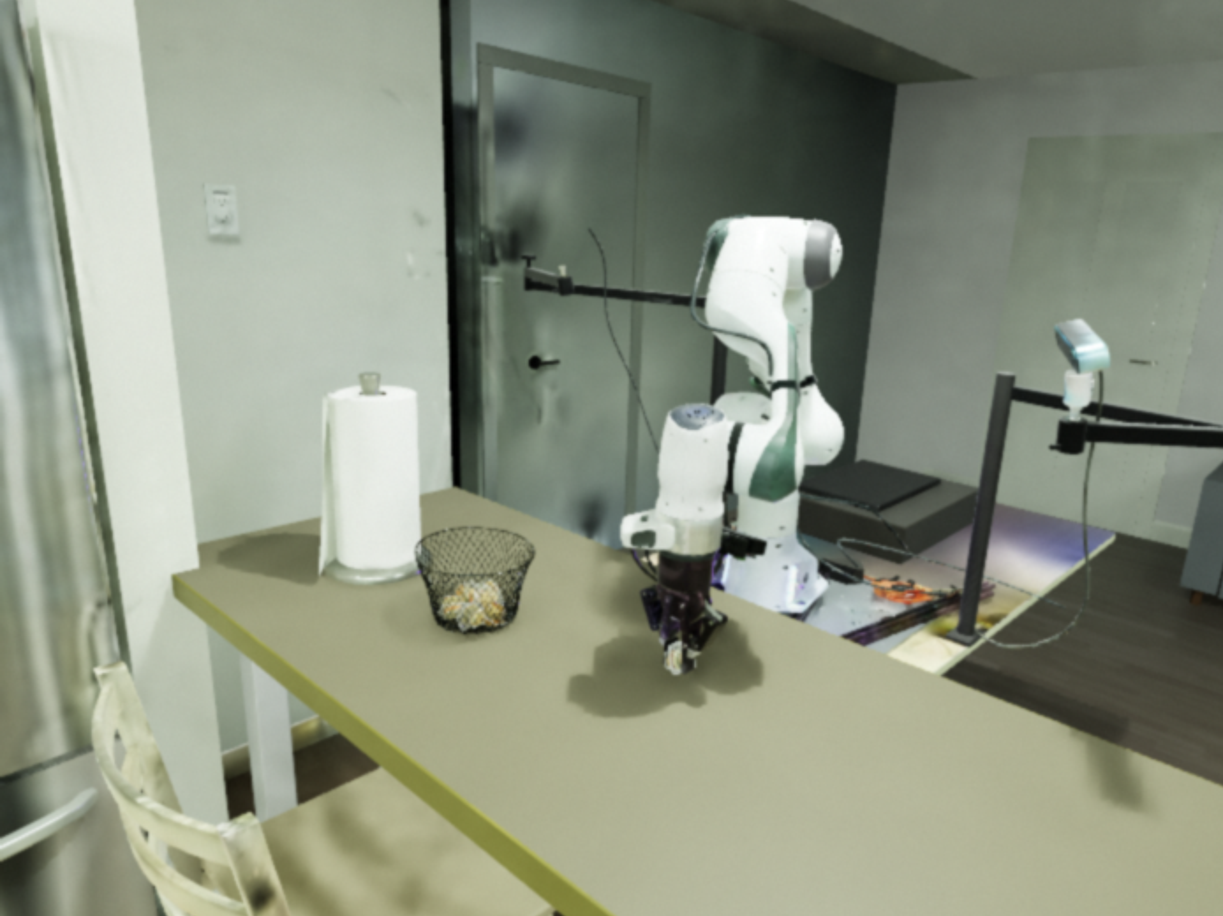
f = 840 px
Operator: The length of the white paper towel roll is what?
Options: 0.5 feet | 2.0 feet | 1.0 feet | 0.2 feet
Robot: 1.0 feet
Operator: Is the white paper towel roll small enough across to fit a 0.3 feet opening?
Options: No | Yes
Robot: No
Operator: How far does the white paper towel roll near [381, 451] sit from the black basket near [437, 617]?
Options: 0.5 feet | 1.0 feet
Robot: 1.0 feet
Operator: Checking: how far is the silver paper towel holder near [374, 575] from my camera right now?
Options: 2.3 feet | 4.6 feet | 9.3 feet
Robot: 4.6 feet
